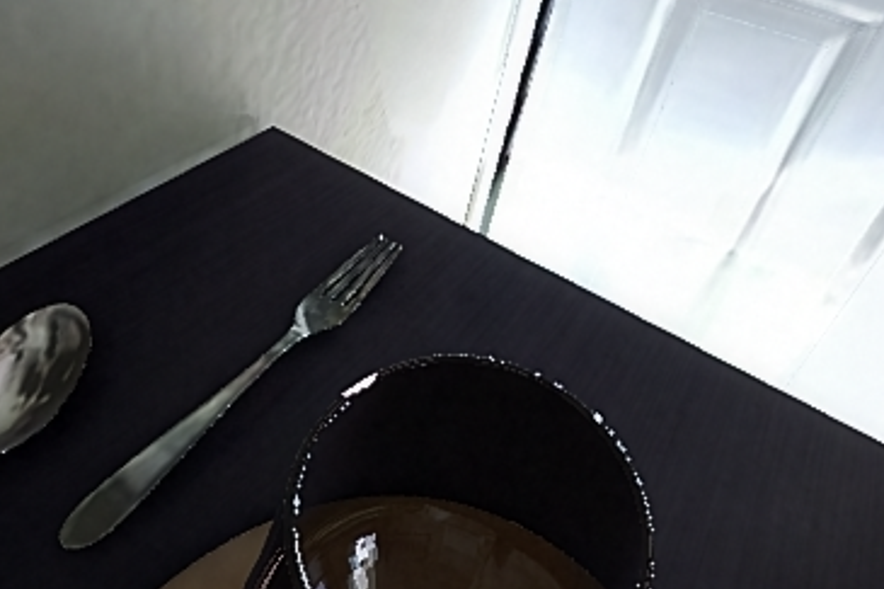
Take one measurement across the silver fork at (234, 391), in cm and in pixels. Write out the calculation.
True size ~ 16.5 cm
Edge pixels: (64, 547), (394, 245)
Size in the image = sqrt((394 - 64)**2 + (547 - 245)**2) = 447 px
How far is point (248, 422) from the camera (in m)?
0.262
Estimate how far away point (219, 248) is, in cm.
32.8
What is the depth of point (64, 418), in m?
0.247
